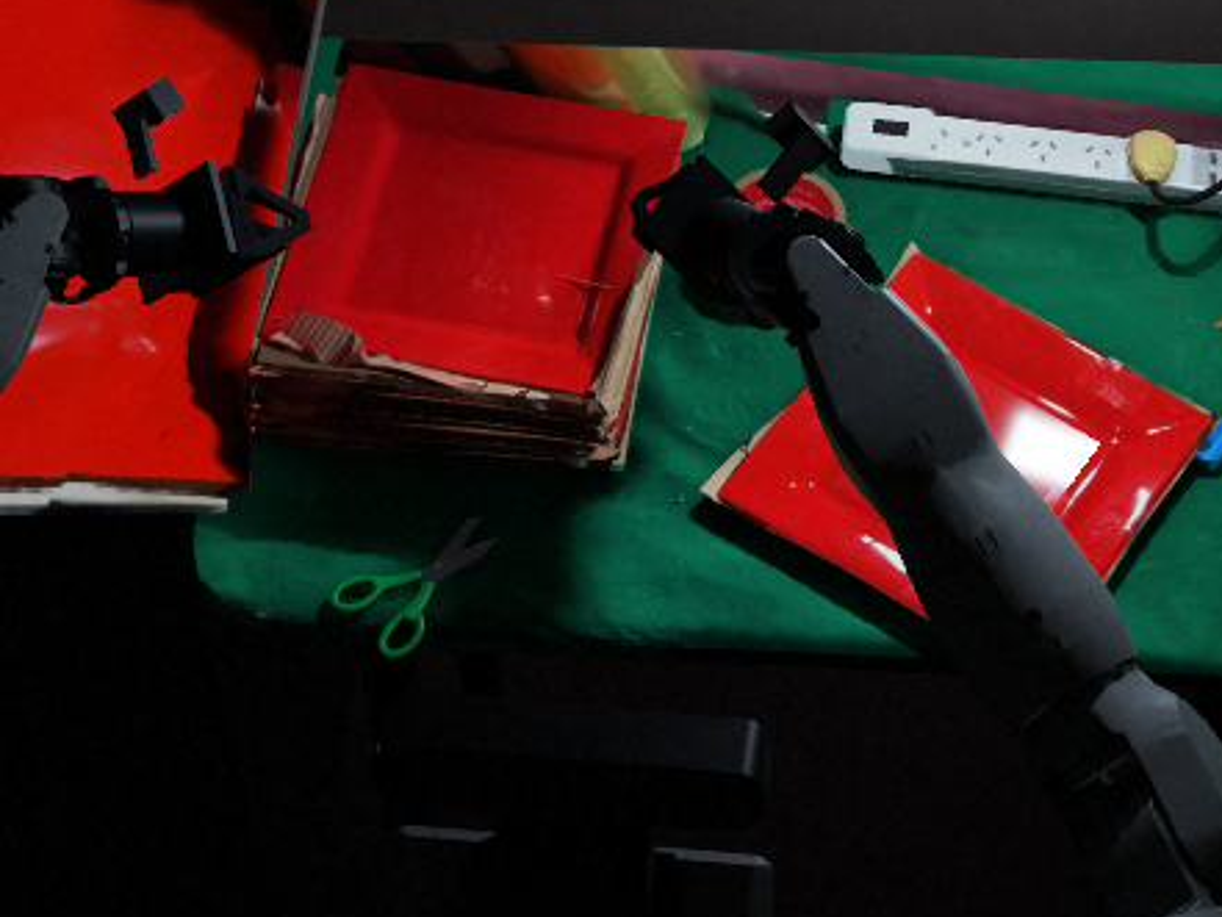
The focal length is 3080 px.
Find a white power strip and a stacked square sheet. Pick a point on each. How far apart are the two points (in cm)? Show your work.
White power strip: pixel (1043, 167), depth ≈ 229.3 cm
Stacked square sheet: pixel (583, 428), depth ≈ 210.0 cm
Gap across the image ≈ 37.3 cm
Depth gap = 229.3 − 210.0 = 19.3 cm
Straight-line distance = √(gap across the image² + depth gap²) = √(37.3² + 19.3²) = 42.0 cm
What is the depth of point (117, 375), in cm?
211.5
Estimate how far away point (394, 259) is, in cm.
214.1
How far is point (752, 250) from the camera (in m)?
2.02
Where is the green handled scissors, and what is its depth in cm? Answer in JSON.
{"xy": [455, 561], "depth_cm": 209.3}
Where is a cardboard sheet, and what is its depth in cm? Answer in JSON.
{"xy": [322, 347], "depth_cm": 207.1}
